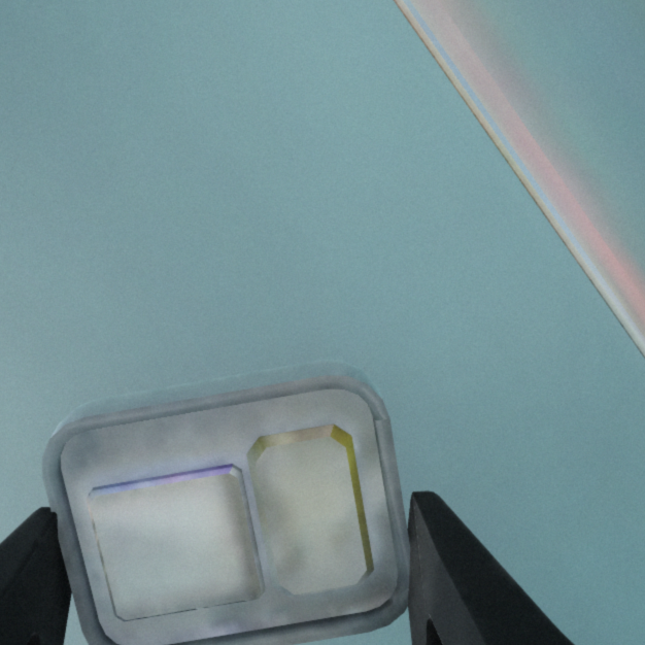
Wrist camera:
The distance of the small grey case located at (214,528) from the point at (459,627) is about thirty-five millimetres.
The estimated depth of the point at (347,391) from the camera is one hundred two millimetres.
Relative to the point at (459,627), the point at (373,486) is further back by twenty-four millimetres.
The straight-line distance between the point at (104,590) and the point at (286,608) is twenty-four millimetres.
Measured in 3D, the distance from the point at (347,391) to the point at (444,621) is twenty-eight millimetres.
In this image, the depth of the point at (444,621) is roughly eighty-eight millimetres.
